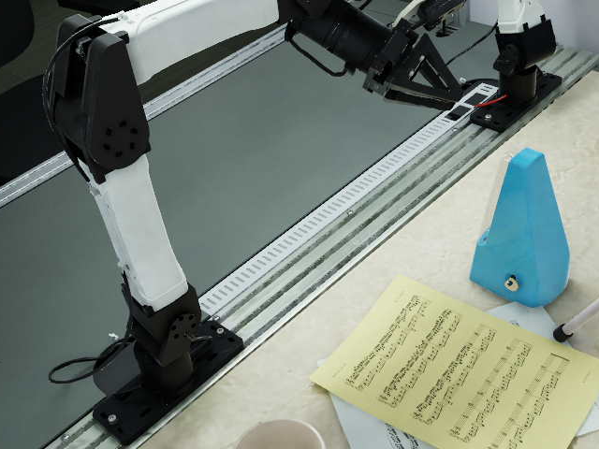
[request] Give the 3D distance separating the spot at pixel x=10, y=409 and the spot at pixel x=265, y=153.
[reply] Around 0.601 metres, point to point.
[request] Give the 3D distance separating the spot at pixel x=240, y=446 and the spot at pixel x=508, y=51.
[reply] Around 0.848 metres, point to point.
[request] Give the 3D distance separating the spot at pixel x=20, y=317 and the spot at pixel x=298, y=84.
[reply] Around 0.704 metres, point to point.
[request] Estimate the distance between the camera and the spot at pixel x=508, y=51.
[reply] It's roughly 1.338 metres from the lens.
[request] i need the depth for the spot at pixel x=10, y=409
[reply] Around 1.025 metres.
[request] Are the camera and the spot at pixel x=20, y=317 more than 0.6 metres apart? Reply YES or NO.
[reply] YES.
